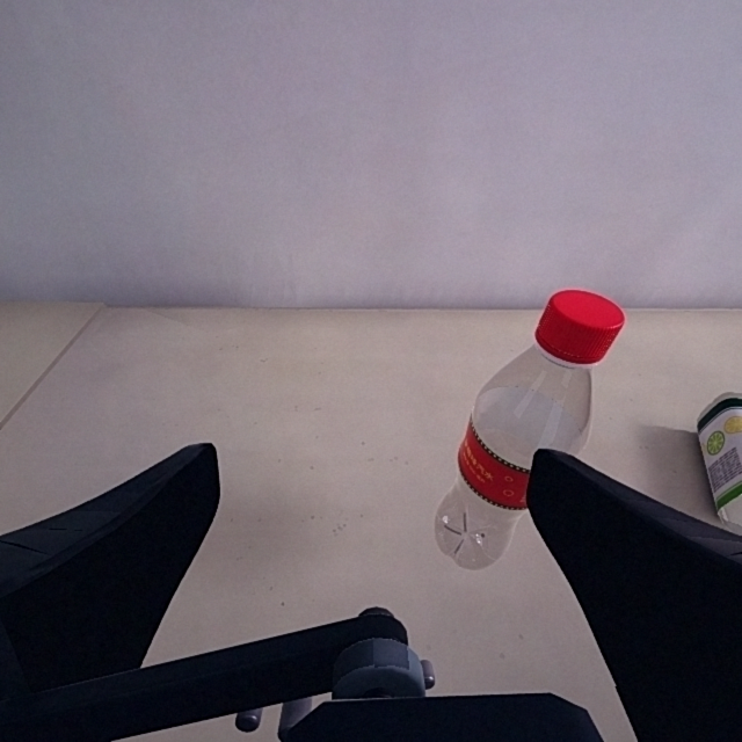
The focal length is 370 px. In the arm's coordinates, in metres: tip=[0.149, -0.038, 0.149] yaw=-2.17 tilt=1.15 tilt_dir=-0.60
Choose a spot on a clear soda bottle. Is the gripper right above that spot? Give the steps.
Clear soda bottle: pixel (472, 526)
Spot straight below the gripper: (361, 629)
Gap right in the image ≈ 0.074 m
Gap up in the image ≈ 0.044 m
Image right, in the arm's axes = (cos(yaw), sin(yaw)) = (cos(-2.17), sin(-2.17)) = (-0.564, -0.826)
Image up, in the arm's axes = (-sin(yaw), cos(yaw)) = (0.826, -0.564)
Move = gap right × image right + gap up × image up = 0.074 × (-0.564, -0.826) + 0.044 × (0.826, -0.564) = (-0.005, -0.086) m
Goal = tip + move = (0.149, -0.038) + (-0.005, -0.086) = (0.144, -0.124) m
Length of the move = √((-0.005)² + (-0.086)²) = 0.086 m
Lined up (within 0.02 m)? 0.086 ≥ 0.02, so no
